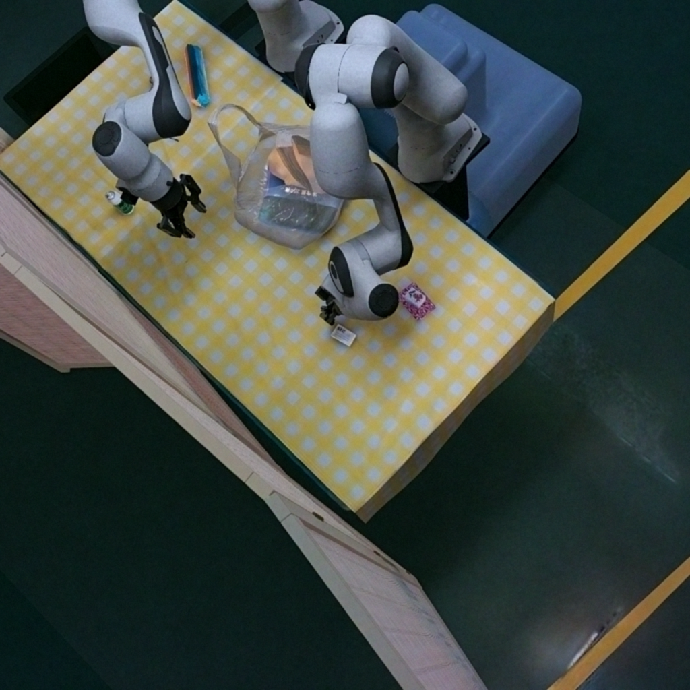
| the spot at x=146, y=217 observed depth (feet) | 8 |
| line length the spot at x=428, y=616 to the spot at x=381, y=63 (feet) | 4 |
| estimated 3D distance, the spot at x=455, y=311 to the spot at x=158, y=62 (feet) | 3 |
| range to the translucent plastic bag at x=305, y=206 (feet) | 7 |
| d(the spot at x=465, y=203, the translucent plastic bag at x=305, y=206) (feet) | 2 |
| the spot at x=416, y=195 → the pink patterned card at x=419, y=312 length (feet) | 1 |
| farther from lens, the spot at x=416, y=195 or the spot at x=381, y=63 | spot at x=416, y=195 |
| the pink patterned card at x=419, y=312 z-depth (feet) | 7 |
